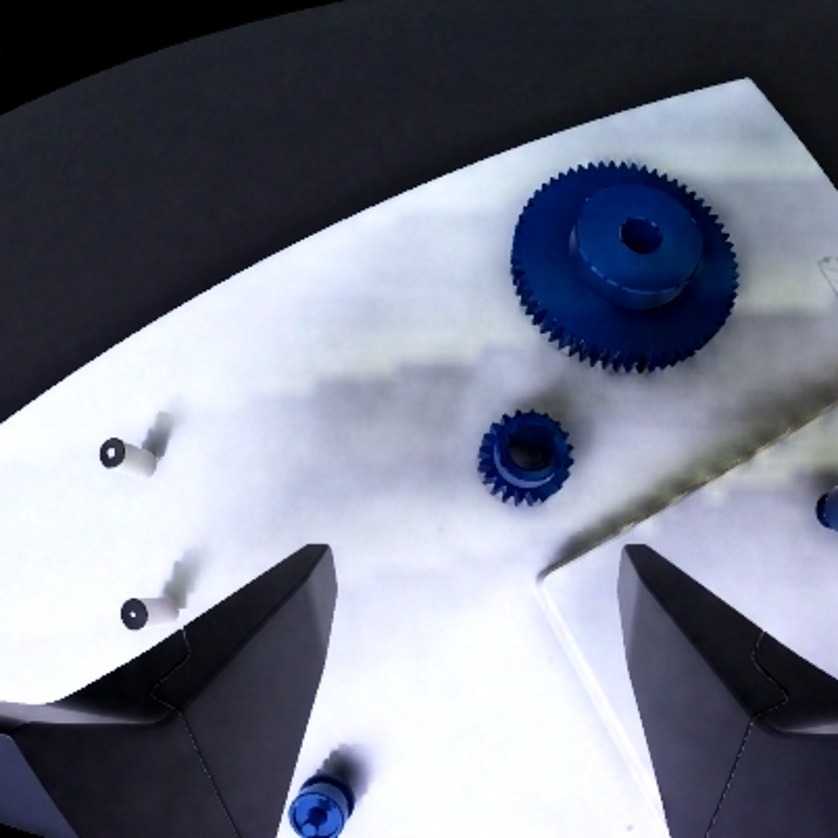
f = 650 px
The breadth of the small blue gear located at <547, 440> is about 23 millimetres.
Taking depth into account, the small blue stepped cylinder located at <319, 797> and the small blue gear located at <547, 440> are 99 millimetres apart.
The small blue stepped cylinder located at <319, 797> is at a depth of 135 millimetres.
